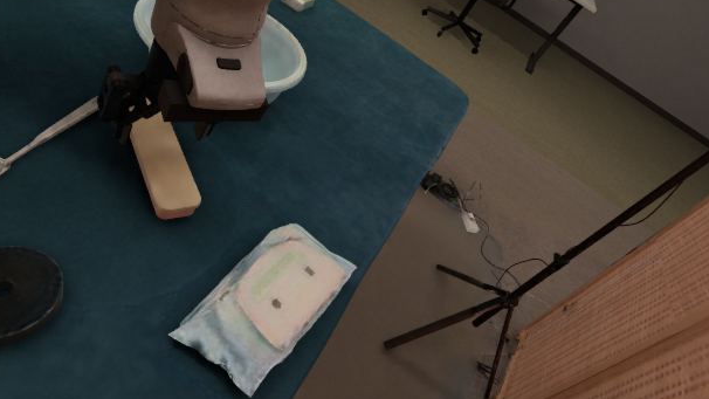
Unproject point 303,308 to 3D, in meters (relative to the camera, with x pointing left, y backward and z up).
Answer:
(0.052, -0.438, -0.106)

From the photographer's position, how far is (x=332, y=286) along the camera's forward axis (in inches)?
18.55

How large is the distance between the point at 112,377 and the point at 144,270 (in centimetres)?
10.5

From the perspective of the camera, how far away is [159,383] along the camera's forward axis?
389mm

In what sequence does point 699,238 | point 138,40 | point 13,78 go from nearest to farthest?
1. point 13,78
2. point 138,40
3. point 699,238

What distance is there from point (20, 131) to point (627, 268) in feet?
4.97

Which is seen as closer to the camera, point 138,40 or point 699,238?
point 138,40

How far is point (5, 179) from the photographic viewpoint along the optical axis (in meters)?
0.44

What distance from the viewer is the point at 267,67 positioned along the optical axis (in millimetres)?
754

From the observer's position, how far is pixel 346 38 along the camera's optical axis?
3.365ft

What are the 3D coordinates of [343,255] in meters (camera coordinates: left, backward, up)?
(0.017, -0.579, -0.072)

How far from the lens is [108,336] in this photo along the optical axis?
392mm

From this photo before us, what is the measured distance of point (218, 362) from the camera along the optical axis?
399mm

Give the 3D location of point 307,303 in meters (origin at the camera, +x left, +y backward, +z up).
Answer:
(0.049, -0.443, -0.103)

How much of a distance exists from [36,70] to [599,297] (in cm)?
150.2

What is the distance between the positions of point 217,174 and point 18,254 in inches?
9.23

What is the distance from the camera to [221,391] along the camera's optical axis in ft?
1.34

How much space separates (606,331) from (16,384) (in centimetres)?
127.2

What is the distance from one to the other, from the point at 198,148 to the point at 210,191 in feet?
0.25

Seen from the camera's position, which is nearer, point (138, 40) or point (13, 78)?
point (13, 78)

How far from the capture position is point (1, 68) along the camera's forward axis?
0.52m

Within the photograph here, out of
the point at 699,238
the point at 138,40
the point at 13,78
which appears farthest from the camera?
the point at 699,238
